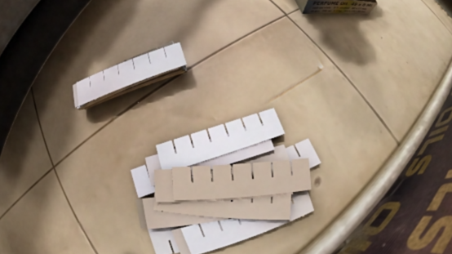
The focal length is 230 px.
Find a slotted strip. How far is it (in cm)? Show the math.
Pixel: (179, 180)
Edge pixels: (240, 163), (242, 196)
Size in pixels = sqrt((242 - 240)^2 + (196 - 163)^2) = 33 px
Actual size ≈ 3.4 cm
Distance from the camera = focal length * actual size / size in pixels = 230 * 3.4 / 33 = 23.7 cm
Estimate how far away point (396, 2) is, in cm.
39.7
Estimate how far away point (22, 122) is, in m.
0.239
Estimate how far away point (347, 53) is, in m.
0.327
